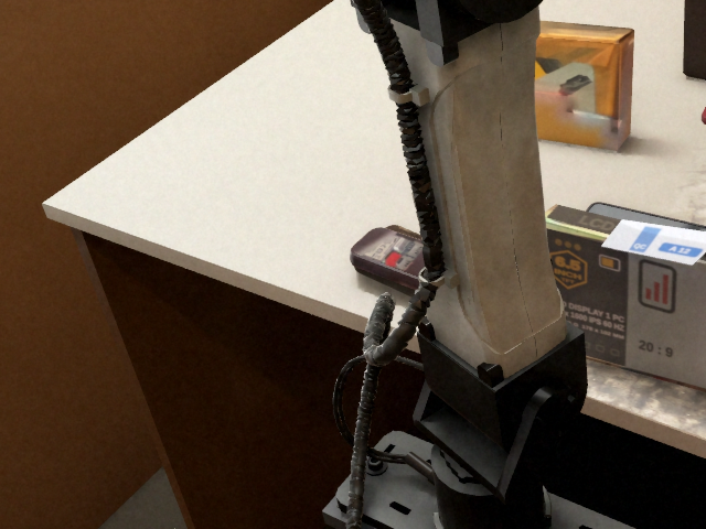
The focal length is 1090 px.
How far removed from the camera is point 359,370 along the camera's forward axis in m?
1.621

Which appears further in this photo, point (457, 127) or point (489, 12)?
point (457, 127)

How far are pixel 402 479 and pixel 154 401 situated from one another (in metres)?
0.638

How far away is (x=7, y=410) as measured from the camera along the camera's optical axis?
4.975ft

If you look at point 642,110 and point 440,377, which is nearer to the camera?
point 440,377

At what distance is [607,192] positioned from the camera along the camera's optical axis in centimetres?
95.0

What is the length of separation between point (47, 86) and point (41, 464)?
0.554m

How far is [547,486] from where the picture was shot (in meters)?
1.649

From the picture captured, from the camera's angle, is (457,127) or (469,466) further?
(469,466)

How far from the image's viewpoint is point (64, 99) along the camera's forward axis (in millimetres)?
1459

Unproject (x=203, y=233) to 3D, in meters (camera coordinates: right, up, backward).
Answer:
(-0.138, 0.029, -1.003)

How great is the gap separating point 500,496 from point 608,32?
0.521 meters

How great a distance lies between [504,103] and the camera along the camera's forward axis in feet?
1.574

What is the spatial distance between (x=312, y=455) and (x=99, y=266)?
0.548 m

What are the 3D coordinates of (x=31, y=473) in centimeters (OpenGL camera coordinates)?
(-46.7, -30.3, -158.2)

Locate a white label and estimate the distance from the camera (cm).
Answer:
[646, 236], 72.2 cm

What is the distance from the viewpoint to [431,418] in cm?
63.5

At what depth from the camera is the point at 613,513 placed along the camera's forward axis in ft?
5.215
